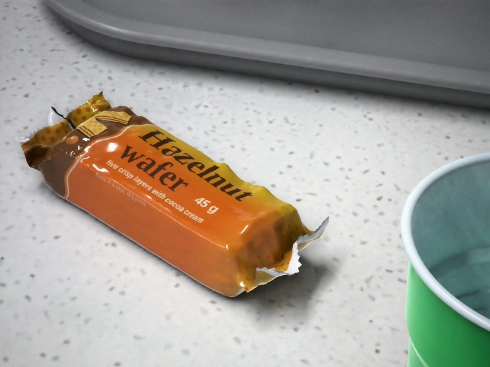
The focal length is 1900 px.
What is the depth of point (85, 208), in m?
0.702
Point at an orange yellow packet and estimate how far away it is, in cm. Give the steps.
Location: (132, 161)
Edges: (137, 243), (191, 145)
Size in the image = √((191 − 137)² + (243 − 145)²) = 112 px
Real size ≈ 4.3 cm
Distance = focal length × real size / size in the image = 1900 × 4.3 / 112 = 72.9 cm
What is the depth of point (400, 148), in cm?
76.6
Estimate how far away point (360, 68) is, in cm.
77.9
